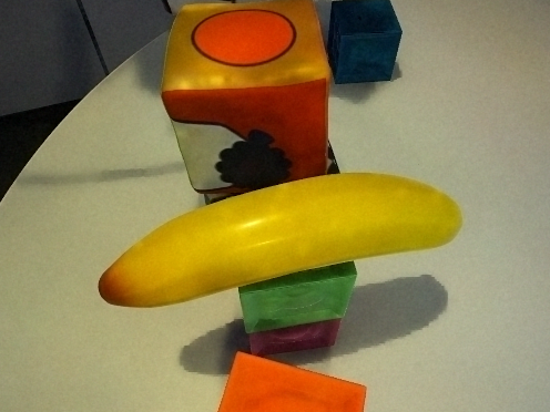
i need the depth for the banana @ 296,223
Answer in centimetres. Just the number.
17.9
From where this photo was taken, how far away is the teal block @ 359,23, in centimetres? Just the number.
40.8
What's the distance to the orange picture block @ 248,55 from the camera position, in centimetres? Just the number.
21.5
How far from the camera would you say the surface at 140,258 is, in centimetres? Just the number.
18.6
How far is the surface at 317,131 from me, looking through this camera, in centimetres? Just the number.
22.3
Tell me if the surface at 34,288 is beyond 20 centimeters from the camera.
yes
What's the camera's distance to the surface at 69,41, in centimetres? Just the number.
135.2
